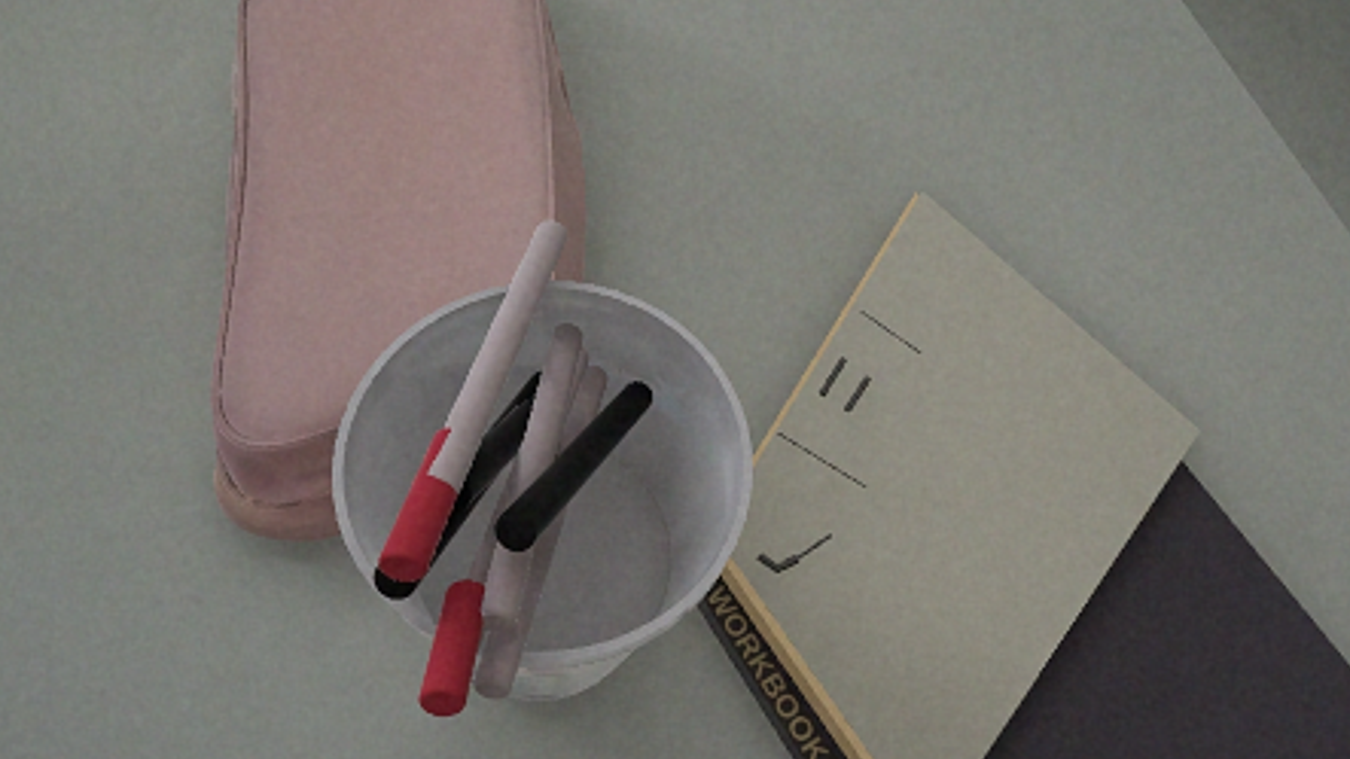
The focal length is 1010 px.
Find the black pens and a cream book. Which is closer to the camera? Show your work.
Black pens: at (556, 489), depth ≈ 19.7 cm
Cream book: at (863, 489), depth ≈ 34.5 cm
Comparison: 19.7 < 34.5
Closer: black pens
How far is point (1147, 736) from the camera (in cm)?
33.5
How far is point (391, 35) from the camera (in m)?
0.362
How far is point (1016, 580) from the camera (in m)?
0.339
